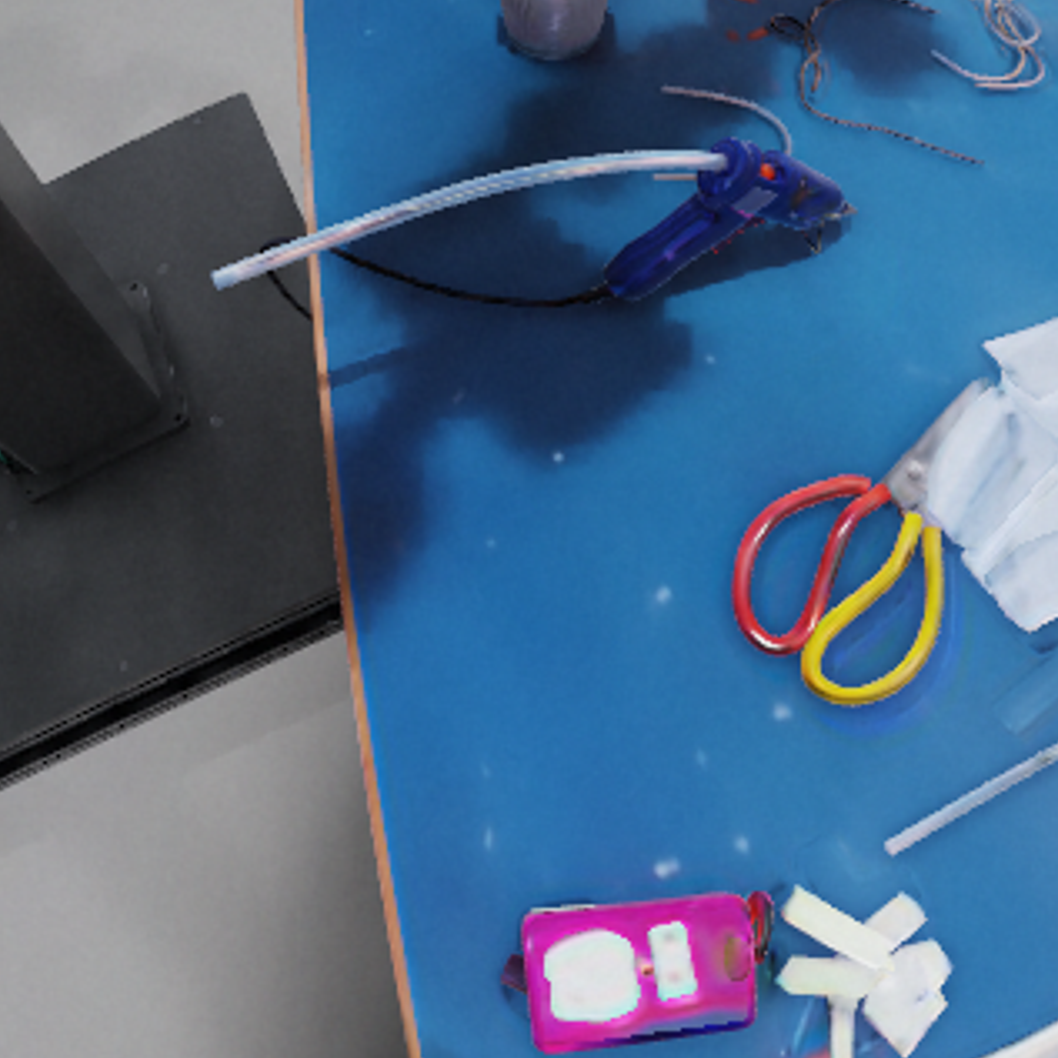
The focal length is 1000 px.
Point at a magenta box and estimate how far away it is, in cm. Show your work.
Position in the image: (689, 949)
Edge pixels: (510, 984), (764, 960)
Span in the image = √((764 - 510)² + (984 - 960)²) = 255 px
True span ≈ 11.1 cm
Distance from the camera = focal length × true span / span in the image = 1000 × 11.1 / 255 = 43.5 cm
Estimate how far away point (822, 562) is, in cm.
46.1
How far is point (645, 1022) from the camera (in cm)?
39.4
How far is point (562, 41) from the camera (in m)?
0.516
